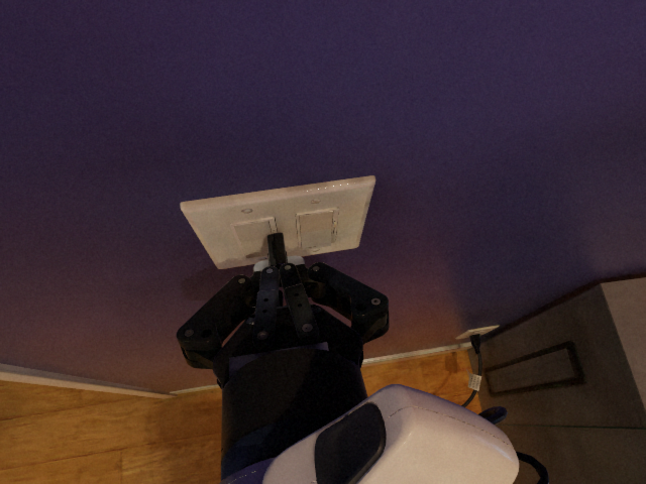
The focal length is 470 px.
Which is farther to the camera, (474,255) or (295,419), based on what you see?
(474,255)

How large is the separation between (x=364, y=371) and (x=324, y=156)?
125.9cm

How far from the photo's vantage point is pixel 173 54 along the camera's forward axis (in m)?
0.182

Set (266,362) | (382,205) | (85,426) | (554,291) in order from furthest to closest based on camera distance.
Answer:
(85,426) > (554,291) > (382,205) > (266,362)

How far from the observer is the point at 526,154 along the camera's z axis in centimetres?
31.2

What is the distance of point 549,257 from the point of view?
1.933 feet

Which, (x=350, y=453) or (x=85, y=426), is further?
(x=85, y=426)

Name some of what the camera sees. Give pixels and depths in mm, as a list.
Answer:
- light switch (255, 245): 362 mm

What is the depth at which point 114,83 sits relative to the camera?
0.191m

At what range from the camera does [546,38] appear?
209 millimetres

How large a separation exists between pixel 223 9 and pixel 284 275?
16.9cm

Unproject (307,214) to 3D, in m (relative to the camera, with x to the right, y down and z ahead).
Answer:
(-0.011, -0.019, 0.326)

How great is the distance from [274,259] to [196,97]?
0.443 feet

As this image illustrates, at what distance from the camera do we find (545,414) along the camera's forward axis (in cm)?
100.2

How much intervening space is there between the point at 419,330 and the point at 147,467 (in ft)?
3.011

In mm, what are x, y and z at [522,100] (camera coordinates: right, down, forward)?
(108, -77, 251)

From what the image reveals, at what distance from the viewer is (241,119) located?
0.227m

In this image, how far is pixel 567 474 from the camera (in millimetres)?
940
